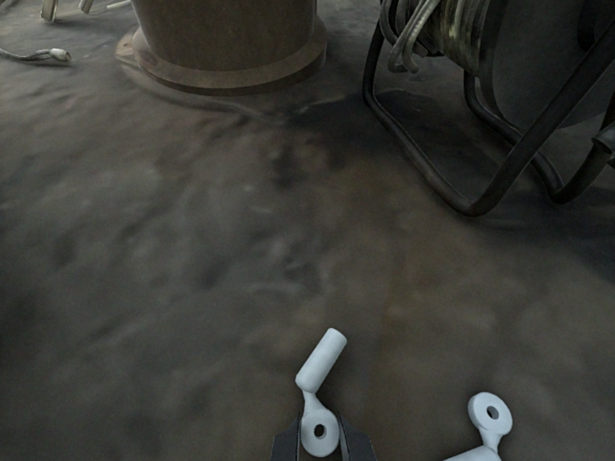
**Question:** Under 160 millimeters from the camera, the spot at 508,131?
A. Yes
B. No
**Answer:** B

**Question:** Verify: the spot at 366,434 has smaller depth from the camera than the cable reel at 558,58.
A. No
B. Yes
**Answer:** B

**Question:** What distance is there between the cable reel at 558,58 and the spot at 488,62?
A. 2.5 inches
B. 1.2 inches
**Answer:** A

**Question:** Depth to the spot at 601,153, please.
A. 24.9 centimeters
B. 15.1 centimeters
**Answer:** A

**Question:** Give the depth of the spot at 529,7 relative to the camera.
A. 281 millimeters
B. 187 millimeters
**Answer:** B

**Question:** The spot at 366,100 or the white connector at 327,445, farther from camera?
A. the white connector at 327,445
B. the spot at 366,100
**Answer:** B

